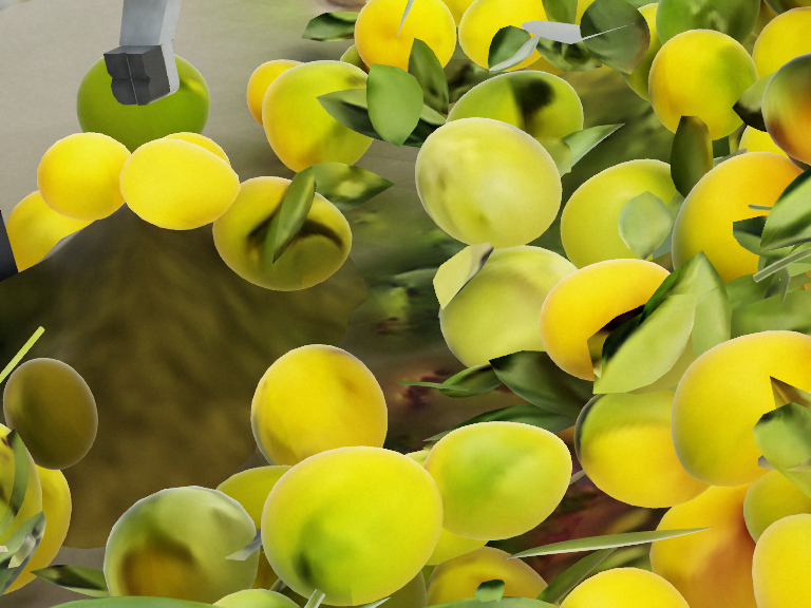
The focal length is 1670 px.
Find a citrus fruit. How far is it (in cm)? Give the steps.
Position in the image: (497, 479)
Edge pixels: (484, 422), (520, 535)
Size in the image = sqrt((520 - 484)^2 + (535 - 422)^2) = 119 px
True size ≈ 3.9 cm
Depth = focal length * true size / size in the image = 1670 * 3.9 / 119 = 54.7 cm
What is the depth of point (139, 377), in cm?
82.4
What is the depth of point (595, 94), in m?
1.071
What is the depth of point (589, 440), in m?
0.555
